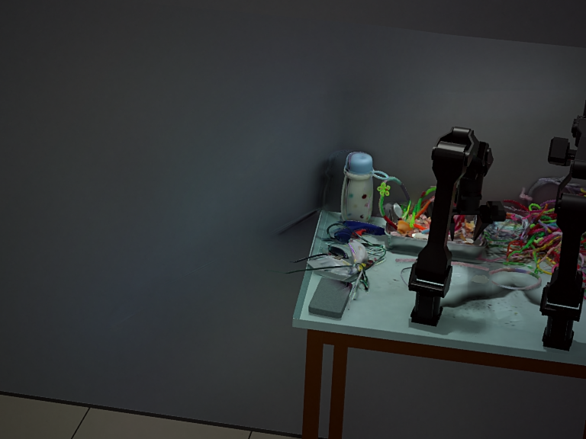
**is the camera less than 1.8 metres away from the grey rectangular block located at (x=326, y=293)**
No

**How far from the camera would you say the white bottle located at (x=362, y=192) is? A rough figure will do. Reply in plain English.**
Looking through the camera, the white bottle located at (x=362, y=192) is about 3.5 metres away.

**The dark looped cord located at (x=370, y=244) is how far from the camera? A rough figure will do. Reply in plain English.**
The camera is separated from the dark looped cord located at (x=370, y=244) by 3.4 metres.

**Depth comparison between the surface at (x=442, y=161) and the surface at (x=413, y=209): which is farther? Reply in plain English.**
Between the surface at (x=413, y=209) and the surface at (x=442, y=161), the one that lies farther from the camera is the surface at (x=413, y=209).

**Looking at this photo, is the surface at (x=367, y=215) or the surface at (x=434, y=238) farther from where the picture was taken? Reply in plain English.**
Out of the surface at (x=367, y=215) and the surface at (x=434, y=238), the one further from the camera is the surface at (x=367, y=215).

